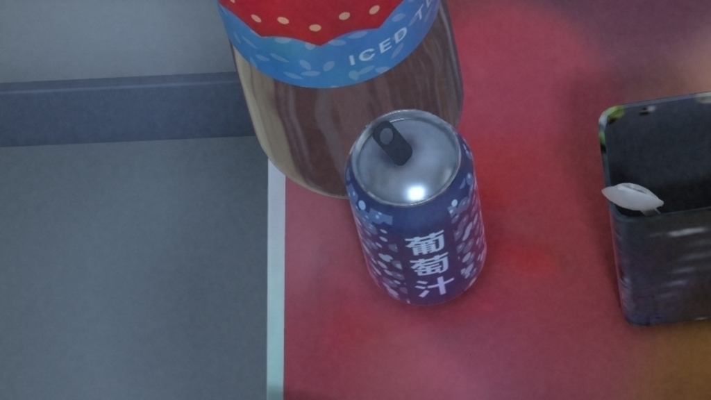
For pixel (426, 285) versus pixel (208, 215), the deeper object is pixel (208, 215).
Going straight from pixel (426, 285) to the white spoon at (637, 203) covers 157 millimetres.
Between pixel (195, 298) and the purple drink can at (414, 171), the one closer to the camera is the purple drink can at (414, 171).
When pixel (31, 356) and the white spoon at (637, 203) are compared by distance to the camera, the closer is the white spoon at (637, 203).
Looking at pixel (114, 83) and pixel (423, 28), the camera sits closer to pixel (423, 28).
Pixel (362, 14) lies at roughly 1073 millimetres from the camera.
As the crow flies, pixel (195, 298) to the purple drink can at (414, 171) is 952 millimetres.
